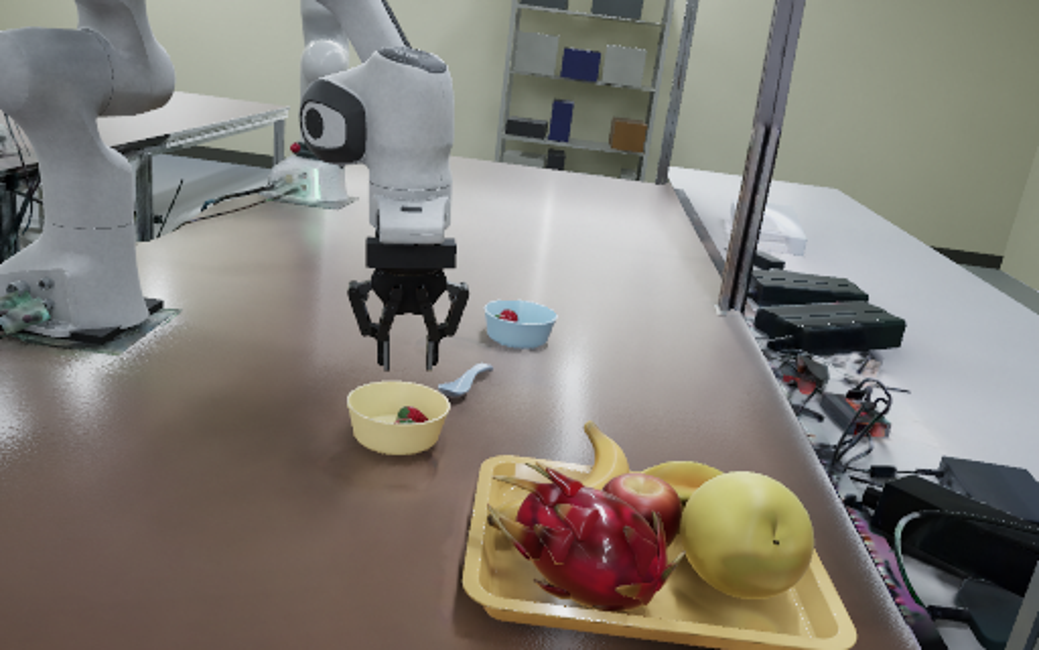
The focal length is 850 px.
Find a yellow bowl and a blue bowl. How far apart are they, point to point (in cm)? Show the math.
Yellow bowl: pixel (380, 435), depth ≈ 95.0 cm
Blue bowl: pixel (530, 328), depth ≈ 131.8 cm
Difference across the image ≈ 20.9 cm
Depth difference = 131.8 − 95.0 = 36.8 cm
Straight-line distance = √(difference across the image² + depth difference²) = √(20.9² + 36.8²) = 42.3 cm
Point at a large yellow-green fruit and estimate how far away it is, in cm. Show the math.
Pixel: (743, 523)
Edges: (699, 487), (795, 583)
Apparent span = √((795 − 699)² + (583 − 487)²) = 136 px
Physical span ≈ 11.4 cm
Distance from the camera = focal length × physical span ÷ apparent span = 850 × 11.4 ÷ 136 = 71.2 cm
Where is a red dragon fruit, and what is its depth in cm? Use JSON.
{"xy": [617, 569], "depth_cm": 69.8}
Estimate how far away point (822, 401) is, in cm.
129.4
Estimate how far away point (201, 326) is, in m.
1.270
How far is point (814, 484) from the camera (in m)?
1.010
